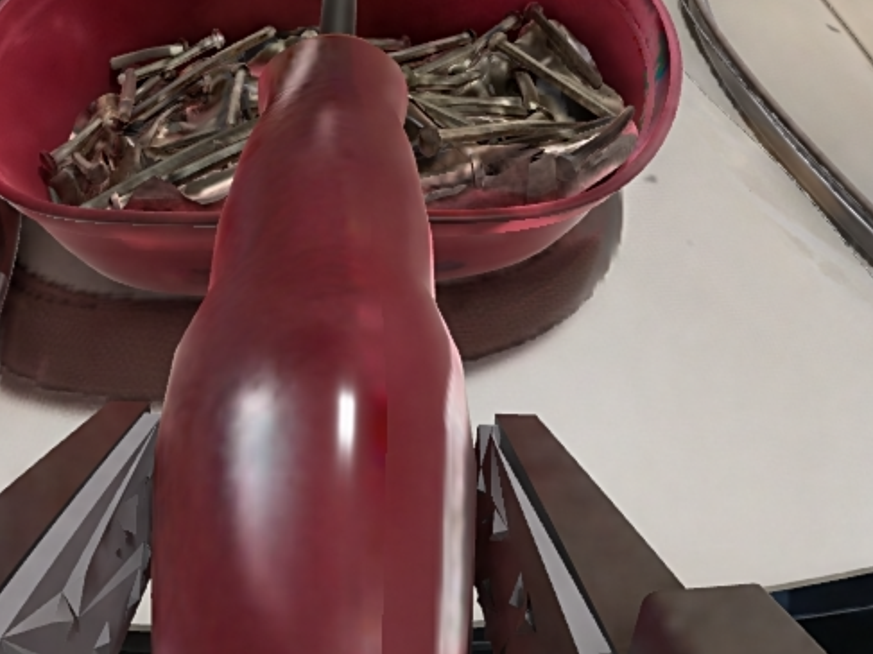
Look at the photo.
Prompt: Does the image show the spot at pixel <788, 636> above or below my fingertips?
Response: Below.

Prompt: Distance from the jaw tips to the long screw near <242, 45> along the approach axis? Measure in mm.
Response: 185

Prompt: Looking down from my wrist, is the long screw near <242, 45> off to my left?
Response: Yes.

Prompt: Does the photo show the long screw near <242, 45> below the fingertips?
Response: No.

